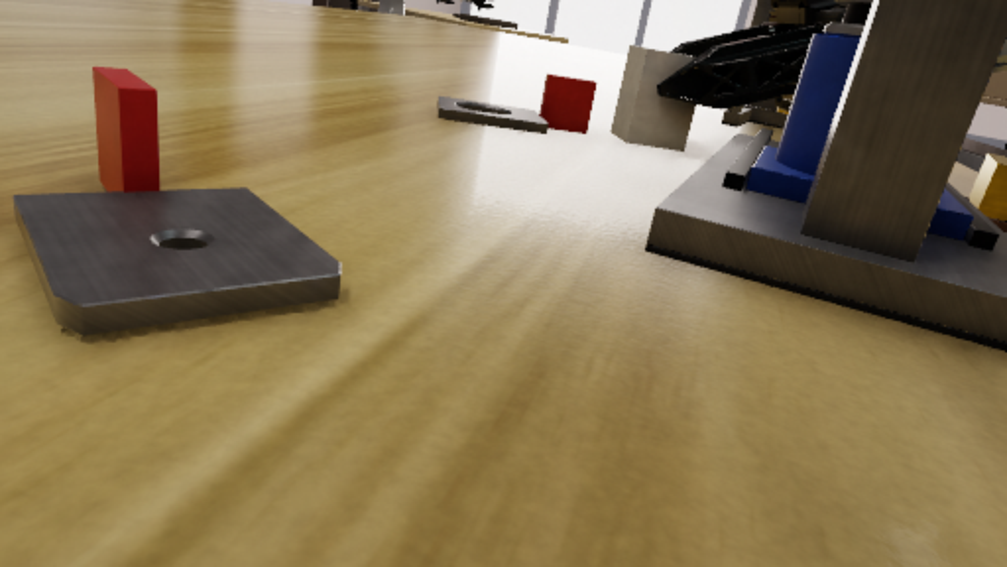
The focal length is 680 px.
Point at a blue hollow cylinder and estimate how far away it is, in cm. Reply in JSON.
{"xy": [856, 225], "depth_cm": 16.4}
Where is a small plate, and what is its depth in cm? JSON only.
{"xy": [122, 229], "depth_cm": 12.1}
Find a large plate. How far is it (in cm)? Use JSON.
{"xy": [557, 109], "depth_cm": 34.1}
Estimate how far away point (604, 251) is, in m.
0.173
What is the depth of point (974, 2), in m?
0.143
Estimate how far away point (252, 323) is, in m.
0.109
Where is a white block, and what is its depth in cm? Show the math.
Position in the image: (644, 75)
Endpoints: (647, 145), (667, 51)
Size in pixels = sqrt((667 - 647)^2 + (145 - 51)^2) = 96 px
Real size: about 4.5 cm
Distance = focal length * real size / size in pixels = 680 * 4.5 / 96 = 31.9 cm
